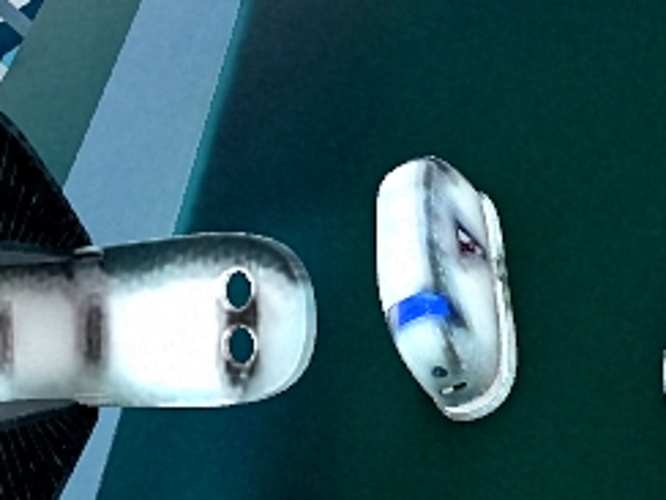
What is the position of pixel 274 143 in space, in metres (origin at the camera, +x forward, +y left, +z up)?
(0.463, 0.029, 0.055)

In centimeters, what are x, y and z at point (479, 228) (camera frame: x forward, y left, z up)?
(30.2, -5.1, 0.7)

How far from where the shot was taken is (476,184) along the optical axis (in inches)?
13.35

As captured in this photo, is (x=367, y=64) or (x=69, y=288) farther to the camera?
(x=367, y=64)

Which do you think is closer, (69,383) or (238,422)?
(69,383)

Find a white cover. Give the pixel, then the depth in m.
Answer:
(102,331), 0.180 m

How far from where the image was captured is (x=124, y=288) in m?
0.177

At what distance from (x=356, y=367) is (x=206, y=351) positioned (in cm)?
16.1

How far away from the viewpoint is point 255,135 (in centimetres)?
48.2

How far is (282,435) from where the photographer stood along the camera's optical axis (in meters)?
0.324

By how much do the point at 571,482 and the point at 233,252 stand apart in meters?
0.128

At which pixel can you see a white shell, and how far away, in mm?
(454, 337), 256 mm

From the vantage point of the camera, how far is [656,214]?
27.2 centimetres

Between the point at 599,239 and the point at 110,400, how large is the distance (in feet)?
0.558

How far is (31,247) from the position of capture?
16.6cm

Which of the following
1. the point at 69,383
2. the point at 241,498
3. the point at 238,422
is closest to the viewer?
the point at 69,383

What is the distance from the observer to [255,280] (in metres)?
0.159

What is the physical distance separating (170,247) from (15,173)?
0.097ft

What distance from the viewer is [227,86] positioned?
1.783 feet
